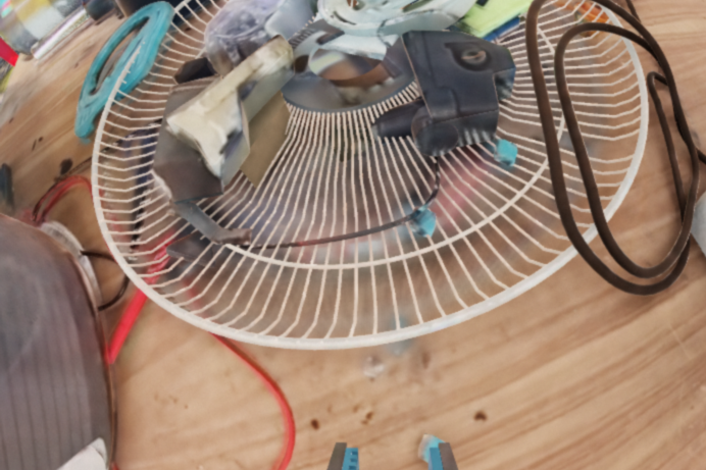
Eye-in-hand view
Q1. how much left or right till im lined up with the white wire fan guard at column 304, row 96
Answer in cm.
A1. Something like 4.7cm left.

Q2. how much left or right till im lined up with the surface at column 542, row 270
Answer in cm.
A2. Something like 5.7cm right.

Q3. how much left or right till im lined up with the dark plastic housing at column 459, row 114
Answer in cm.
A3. Something like 3.2cm right.

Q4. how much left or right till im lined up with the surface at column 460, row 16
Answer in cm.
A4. Something like 4.1cm right.

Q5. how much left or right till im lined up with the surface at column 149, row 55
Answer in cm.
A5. Something like 17.1cm left.

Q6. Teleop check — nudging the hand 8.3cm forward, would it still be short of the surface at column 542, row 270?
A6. No

